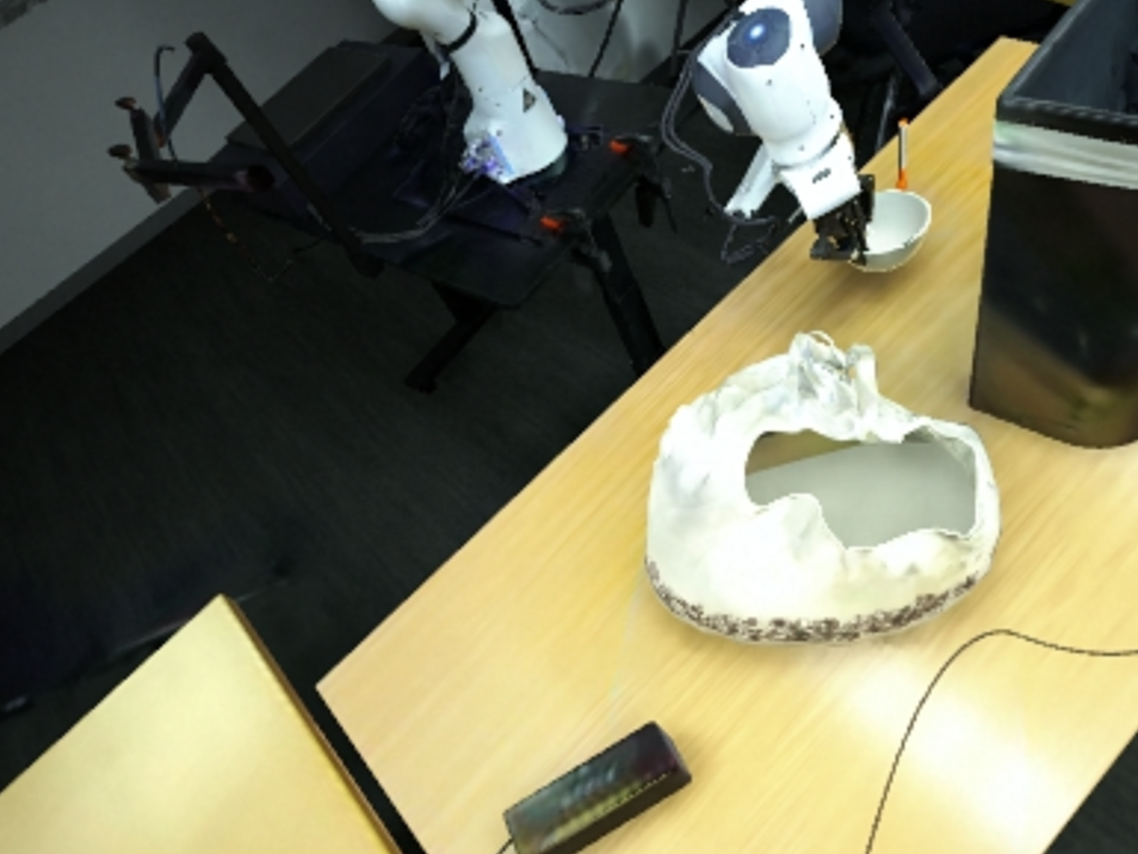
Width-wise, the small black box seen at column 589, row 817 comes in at 7.9 centimetres.
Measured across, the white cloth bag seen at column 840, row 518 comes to 36.1 centimetres.
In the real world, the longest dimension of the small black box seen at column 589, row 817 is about 19.0 centimetres.
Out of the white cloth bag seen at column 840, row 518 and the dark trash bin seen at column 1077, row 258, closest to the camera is the dark trash bin.
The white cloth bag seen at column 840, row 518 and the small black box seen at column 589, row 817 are 45.2 centimetres apart.
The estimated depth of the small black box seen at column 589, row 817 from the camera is 74.2 centimetres.
